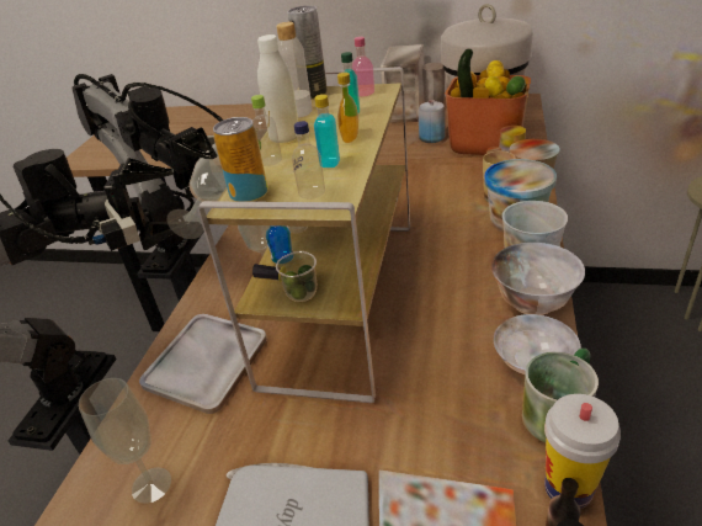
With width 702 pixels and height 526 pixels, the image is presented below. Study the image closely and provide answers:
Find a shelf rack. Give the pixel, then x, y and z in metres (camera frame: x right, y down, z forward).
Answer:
[367,212], at (0.031, -0.094, 1.083)

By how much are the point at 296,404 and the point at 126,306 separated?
5.738ft

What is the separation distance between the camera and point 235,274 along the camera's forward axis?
1.257 metres

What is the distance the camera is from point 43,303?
252.9 cm

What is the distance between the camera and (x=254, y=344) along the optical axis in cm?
106.1

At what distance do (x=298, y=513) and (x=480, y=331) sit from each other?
1.502 ft

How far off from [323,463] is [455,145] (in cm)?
102.2

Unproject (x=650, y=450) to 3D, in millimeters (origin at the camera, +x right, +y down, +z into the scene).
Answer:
(857, 536, 1667)

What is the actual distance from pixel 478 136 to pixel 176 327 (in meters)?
0.926

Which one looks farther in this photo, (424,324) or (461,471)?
(424,324)

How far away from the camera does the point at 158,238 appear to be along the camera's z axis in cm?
92.5

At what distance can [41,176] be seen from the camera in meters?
0.838

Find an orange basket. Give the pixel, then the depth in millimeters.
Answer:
[479, 132], 1541 millimeters

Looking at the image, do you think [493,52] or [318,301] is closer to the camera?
[318,301]

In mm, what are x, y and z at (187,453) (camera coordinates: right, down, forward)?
(-255, 298, 885)

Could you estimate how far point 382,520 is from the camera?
0.767m

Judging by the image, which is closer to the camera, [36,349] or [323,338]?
[36,349]

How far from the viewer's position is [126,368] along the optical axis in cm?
214.2

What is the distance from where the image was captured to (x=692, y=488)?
1.564 metres
